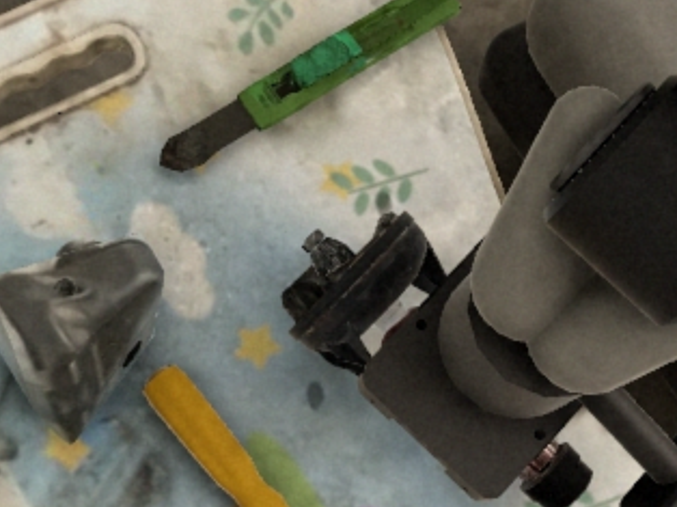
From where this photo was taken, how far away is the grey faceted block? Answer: 509 millimetres
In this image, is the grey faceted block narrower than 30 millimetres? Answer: nope
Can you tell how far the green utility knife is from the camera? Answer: 604 millimetres
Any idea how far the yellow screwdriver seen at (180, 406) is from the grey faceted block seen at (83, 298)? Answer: 66 millimetres
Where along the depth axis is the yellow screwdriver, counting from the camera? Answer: 537 millimetres
